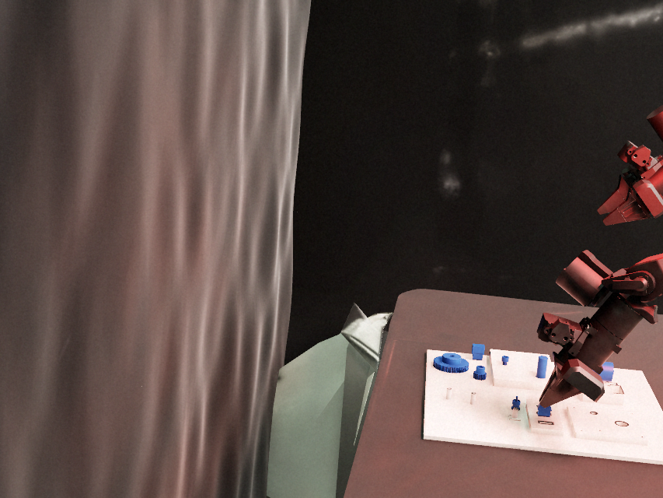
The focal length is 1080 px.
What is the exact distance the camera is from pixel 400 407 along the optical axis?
5.619 ft

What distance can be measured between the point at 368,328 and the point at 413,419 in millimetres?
1109

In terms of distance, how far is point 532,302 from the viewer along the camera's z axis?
233.5 cm

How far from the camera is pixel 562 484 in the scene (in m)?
1.488

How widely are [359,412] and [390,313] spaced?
29.6 centimetres

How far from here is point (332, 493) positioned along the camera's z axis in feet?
9.265

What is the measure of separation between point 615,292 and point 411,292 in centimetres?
82.1

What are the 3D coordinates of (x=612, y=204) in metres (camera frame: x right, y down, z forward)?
(0.503, -0.080, 1.938)

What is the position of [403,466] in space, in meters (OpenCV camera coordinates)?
(0.100, 0.303, 1.506)

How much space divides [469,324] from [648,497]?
72.4 centimetres

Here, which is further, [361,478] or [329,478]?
[329,478]

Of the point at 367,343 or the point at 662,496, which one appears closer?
the point at 662,496

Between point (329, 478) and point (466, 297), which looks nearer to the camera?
point (466, 297)

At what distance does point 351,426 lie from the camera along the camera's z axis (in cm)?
276.4

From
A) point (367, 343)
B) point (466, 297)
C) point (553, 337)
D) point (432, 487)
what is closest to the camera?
point (432, 487)

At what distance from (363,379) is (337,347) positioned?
198mm

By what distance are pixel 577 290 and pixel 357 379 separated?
1.203m

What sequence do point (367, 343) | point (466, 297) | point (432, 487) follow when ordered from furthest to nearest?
point (367, 343)
point (466, 297)
point (432, 487)

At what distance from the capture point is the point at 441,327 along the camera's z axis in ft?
6.951

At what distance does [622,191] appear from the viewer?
6.347ft

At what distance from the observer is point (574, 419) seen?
1676 mm

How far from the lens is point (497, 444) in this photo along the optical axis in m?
1.590

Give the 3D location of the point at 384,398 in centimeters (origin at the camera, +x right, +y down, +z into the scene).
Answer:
(8.5, 24.2, 174.2)
